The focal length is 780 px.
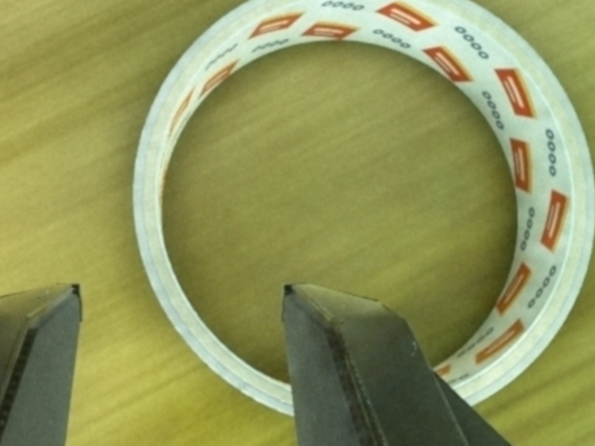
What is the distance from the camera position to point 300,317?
0.094 metres

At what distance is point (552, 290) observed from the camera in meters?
0.141

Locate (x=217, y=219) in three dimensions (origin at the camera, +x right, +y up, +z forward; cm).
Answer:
(-1.6, 0.1, 15.7)

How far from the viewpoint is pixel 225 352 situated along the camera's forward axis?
0.131m

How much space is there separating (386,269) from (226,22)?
5.8cm

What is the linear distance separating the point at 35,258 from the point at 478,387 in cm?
8.6

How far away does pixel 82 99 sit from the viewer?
156mm

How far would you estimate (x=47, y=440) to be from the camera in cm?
8.1

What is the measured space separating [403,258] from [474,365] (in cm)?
2.7

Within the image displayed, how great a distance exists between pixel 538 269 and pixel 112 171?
0.083 meters

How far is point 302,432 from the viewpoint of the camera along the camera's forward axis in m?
0.094

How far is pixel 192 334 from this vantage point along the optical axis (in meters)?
0.131

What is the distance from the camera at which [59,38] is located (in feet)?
0.515

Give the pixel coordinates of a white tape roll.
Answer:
(517,329)

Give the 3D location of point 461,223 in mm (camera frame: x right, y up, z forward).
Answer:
(32, 0, 164)
